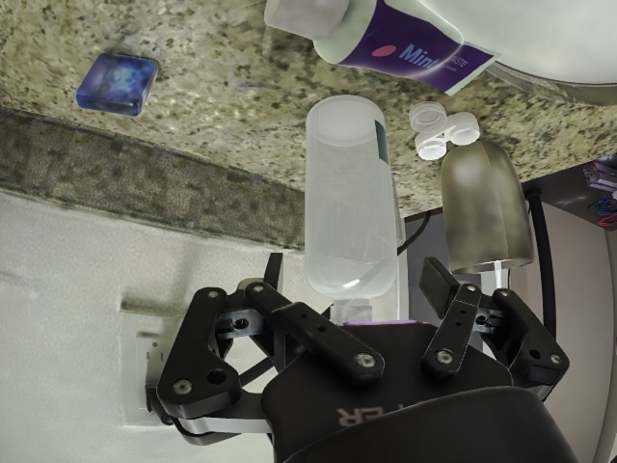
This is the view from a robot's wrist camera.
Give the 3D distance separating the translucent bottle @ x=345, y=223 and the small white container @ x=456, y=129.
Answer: About 120 mm.
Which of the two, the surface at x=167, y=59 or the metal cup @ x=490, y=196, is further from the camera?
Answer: The metal cup @ x=490, y=196.
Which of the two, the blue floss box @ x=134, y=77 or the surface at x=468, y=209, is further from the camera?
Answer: The surface at x=468, y=209.
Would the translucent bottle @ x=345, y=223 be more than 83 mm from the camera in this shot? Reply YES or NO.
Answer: YES.
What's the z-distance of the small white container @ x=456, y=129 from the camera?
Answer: About 175 mm.
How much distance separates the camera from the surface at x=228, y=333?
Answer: About 107 mm.
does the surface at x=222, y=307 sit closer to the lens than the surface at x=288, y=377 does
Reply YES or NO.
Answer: NO.
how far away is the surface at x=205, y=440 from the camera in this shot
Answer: About 64 mm.
